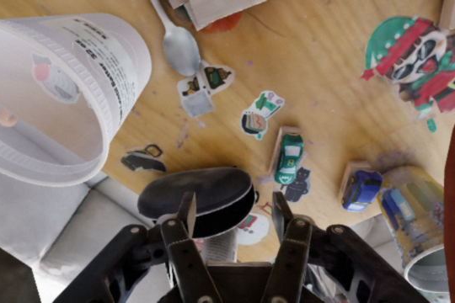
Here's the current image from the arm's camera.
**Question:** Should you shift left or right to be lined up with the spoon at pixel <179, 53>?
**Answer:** Left.

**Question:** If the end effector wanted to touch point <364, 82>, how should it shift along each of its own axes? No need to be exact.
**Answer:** Right: 14 centimeters, up: 8 centimeters, forward: 11 centimeters.

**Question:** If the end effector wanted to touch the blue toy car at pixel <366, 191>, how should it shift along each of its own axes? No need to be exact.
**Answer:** Right: 17 centimeters, down: 5 centimeters, forward: 11 centimeters.

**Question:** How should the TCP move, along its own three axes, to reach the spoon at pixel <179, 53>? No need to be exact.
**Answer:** Left: 5 centimeters, up: 11 centimeters, forward: 11 centimeters.

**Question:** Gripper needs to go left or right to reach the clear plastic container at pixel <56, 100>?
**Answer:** Left.

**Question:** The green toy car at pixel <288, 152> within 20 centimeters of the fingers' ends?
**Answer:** Yep.

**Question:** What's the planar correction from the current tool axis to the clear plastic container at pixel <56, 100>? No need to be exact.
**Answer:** Left: 17 centimeters, up: 7 centimeters.

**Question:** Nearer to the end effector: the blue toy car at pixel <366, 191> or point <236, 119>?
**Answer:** Point <236, 119>.

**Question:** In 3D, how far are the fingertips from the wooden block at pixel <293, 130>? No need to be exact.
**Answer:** ~14 centimeters.

